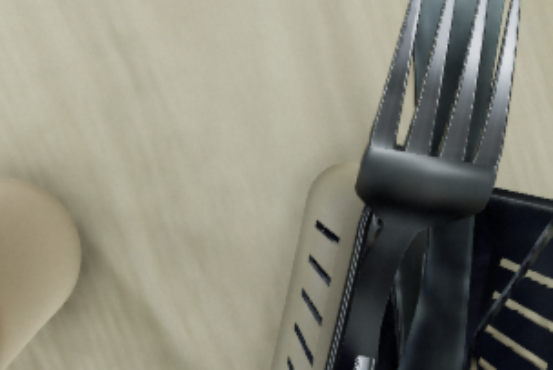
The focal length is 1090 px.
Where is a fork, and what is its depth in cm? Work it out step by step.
Pixel: (386, 179)
Edges: (360, 162), (488, 197)
Size in pixels = √((488 − 360)² + (197 − 162)²) = 133 px
Physical size ≈ 2.8 cm
Depth = focal length × physical size ÷ size in pixels = 1090 × 2.8 ÷ 133 = 22.9 cm
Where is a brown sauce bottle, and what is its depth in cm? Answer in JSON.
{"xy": [0, 292], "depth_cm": 22.2}
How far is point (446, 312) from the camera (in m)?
0.27
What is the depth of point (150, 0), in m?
0.34
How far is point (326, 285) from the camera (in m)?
0.27
